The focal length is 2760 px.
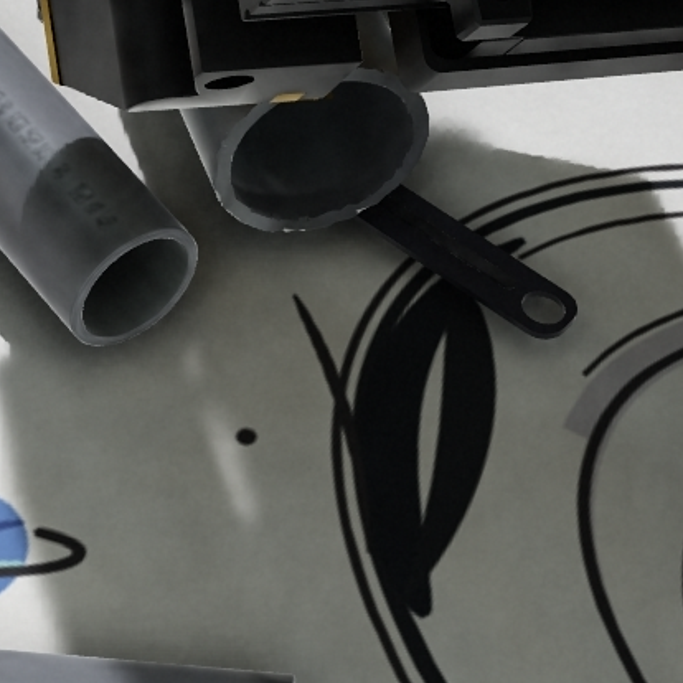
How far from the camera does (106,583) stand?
0.374m

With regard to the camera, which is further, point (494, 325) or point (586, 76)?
point (494, 325)

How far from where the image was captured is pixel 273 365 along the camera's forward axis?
0.398 meters

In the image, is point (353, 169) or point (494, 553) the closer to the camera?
point (494, 553)

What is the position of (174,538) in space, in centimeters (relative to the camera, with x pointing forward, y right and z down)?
(37.9, -2.3, 2.7)

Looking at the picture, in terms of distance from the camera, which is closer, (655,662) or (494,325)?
(655,662)

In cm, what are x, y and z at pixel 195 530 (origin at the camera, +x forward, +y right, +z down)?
(38.0, -2.0, 2.6)

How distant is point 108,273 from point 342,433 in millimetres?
43

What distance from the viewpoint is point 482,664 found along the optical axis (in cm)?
36.9

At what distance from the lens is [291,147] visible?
0.416 meters

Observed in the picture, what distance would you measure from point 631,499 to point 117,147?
9.8cm

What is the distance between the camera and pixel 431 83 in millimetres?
315

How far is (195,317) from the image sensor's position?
1.323 ft

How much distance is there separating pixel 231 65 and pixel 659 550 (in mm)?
106

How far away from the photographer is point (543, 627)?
14.69 inches

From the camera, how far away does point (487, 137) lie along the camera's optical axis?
16.84 inches

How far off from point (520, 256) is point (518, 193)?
0.012m
